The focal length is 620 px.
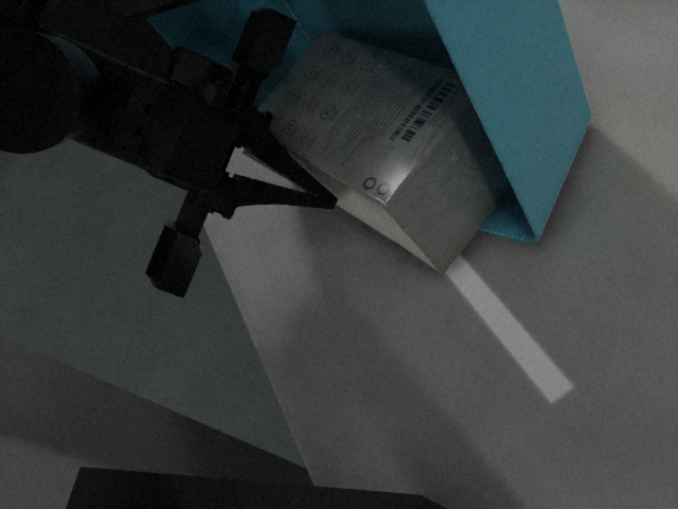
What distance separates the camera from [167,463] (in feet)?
1.827

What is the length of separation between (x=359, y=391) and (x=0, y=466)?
0.263 meters

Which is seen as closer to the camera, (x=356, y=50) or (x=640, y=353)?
(x=640, y=353)

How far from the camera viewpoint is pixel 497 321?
37.2cm

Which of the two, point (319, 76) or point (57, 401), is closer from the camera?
point (319, 76)

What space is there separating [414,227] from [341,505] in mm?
220

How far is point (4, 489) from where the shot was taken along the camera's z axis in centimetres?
45.7

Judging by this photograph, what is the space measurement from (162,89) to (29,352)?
0.266m

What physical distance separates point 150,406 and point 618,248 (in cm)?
44.2

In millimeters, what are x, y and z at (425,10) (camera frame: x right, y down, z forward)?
(55, -156, 398)

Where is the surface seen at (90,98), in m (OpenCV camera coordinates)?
(-0.126, -0.079, 0.316)

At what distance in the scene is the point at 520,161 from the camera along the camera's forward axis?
1.101 feet

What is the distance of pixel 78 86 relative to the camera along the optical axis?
0.292m

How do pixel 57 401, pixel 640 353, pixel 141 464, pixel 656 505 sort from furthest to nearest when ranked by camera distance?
1. pixel 141 464
2. pixel 57 401
3. pixel 640 353
4. pixel 656 505

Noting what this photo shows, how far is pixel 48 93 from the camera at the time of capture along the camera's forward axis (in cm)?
29.1

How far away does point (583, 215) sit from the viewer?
0.377 m

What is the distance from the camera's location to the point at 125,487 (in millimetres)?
217

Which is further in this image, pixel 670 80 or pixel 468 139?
pixel 670 80

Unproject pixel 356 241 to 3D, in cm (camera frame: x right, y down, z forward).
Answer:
(1.3, -1.0, 46.5)

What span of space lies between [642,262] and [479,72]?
0.146 metres

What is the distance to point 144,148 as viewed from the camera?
359mm

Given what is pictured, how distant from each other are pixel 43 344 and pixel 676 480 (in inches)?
83.07

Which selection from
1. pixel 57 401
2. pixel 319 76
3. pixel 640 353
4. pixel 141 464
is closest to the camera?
pixel 640 353
